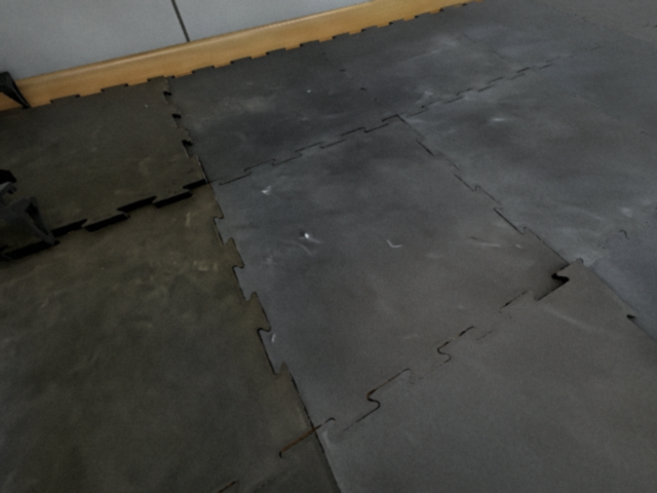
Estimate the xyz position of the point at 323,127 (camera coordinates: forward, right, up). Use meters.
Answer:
(0.633, -0.011, 0.288)

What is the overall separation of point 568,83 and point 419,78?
414 millimetres

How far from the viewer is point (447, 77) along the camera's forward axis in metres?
0.753

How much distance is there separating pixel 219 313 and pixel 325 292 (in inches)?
6.57

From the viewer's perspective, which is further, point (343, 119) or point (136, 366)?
point (343, 119)

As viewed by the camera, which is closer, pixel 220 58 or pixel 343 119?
pixel 343 119

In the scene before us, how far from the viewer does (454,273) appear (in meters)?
0.432

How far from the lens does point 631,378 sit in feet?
1.136

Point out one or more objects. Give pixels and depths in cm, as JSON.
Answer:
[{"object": "grey interlocking floor tile", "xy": [262, 122], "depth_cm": 64.5}]

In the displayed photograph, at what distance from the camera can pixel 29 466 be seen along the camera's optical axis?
0.305m

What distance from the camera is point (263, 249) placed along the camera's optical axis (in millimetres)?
458

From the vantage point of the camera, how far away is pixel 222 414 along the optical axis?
0.331 m

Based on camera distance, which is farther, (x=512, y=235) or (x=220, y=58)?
(x=220, y=58)

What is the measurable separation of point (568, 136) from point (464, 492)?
0.750 m

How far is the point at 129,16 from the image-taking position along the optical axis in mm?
672

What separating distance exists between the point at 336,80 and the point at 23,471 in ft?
3.078

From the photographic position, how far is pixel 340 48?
848 millimetres

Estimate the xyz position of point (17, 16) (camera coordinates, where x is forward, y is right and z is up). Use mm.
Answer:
(589, -703, 519)
